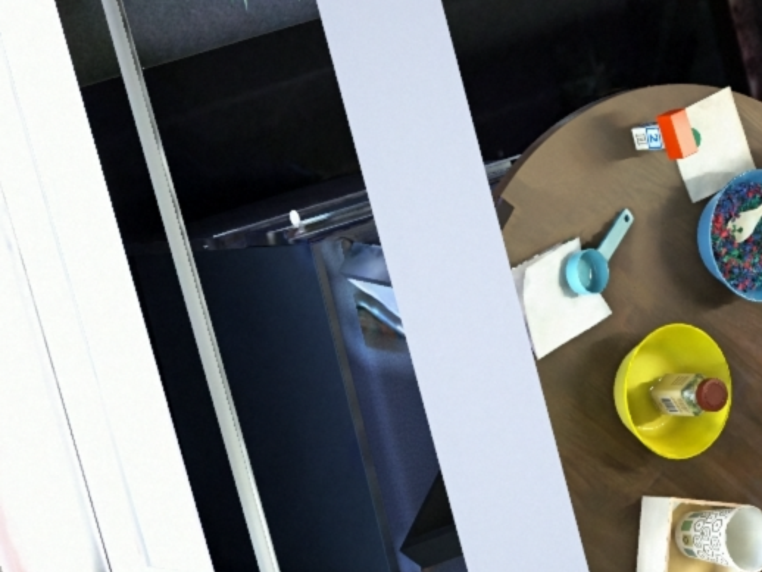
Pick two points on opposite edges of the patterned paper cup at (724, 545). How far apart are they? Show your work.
True span ≈ 7.5 cm
Edge pixels: (724, 508), (724, 566)
Span in pixels = 566 - 508 = 58 px
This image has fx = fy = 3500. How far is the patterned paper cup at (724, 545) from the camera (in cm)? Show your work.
Distance = focal length * true span / span in pixels = 3500 * 7.5 / 58 = 452.6 cm
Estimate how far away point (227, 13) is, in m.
5.03
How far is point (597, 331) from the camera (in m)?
4.56
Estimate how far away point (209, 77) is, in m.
5.44
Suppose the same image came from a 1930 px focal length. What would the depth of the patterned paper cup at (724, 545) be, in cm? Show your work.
Distance = focal length * true span / span in pixels = 1930 * 7.5 / 58 = 249.6 cm
